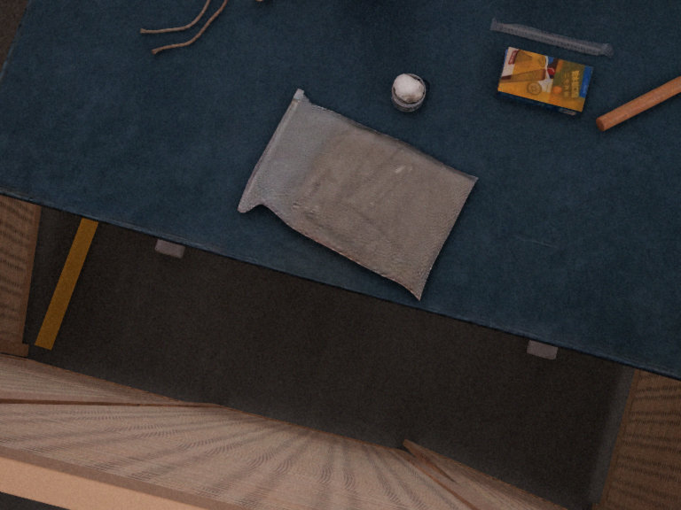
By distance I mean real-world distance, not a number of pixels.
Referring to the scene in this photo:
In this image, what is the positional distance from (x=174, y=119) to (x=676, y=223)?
886mm

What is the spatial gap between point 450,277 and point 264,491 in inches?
35.09

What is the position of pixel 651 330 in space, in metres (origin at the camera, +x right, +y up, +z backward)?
(0.518, -0.126, -1.352)

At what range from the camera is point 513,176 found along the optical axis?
4.603ft

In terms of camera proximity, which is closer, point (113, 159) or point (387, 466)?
point (387, 466)

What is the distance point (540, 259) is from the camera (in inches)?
54.12

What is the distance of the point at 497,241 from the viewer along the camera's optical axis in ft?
4.530

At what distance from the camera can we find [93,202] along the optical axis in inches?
54.85

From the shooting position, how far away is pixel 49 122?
1.421 m

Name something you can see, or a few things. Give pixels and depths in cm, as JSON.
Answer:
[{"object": "plastic wrapped tube", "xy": [496, 27], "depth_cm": 145.0}, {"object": "wooden stick", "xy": [632, 109], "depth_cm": 140.1}]

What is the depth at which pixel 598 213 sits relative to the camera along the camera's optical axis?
1.390 meters

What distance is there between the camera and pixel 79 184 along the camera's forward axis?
139.9 cm

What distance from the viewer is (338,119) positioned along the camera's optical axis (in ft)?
4.605

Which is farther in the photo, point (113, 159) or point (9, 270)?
point (9, 270)

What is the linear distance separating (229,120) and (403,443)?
3.260 ft

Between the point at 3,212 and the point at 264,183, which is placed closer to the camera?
the point at 264,183

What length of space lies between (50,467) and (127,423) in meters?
0.432

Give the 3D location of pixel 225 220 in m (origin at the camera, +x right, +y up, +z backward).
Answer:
(-0.196, 0.058, -1.387)
